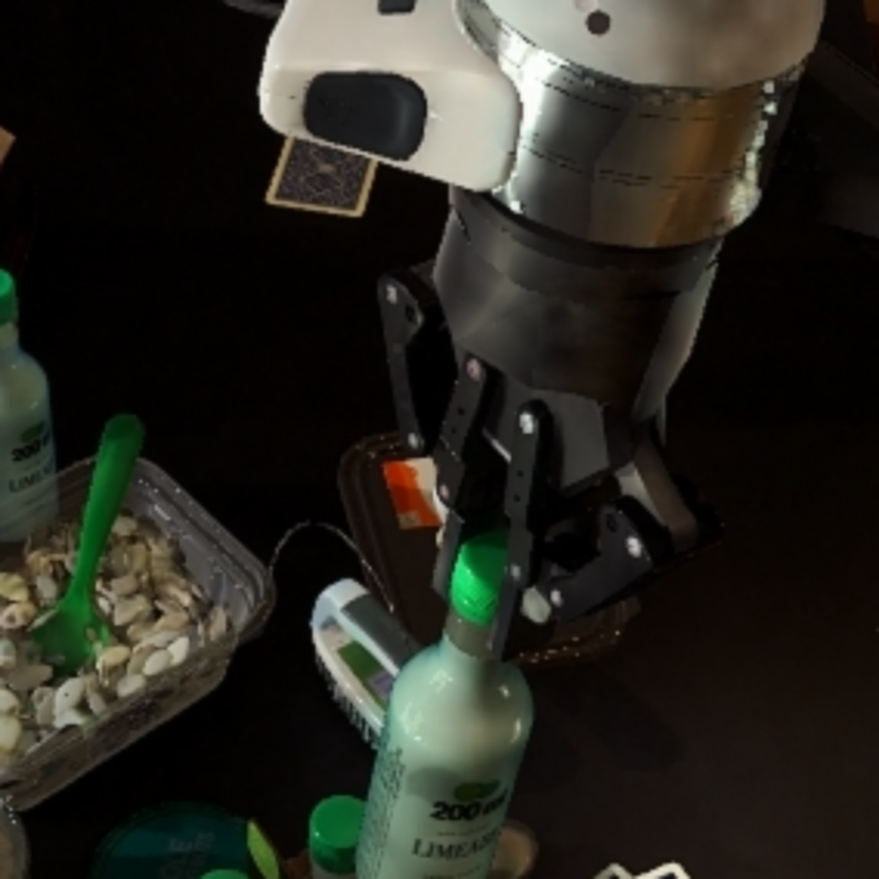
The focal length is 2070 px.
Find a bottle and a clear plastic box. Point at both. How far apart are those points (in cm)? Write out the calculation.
Bottle: at (416, 806), depth ≈ 68.5 cm
Clear plastic box: at (221, 564), depth ≈ 103.8 cm
Offset in the image plane ≈ 12.5 cm
Depth offset = 103.8 − 68.5 = 35.3 cm
Total distance = √(offset in the image plane² + depth offset²) = √(12.5² + 35.3²) = 37.4 cm
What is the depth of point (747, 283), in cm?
131.0
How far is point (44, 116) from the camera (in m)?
1.373
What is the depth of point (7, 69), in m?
1.406
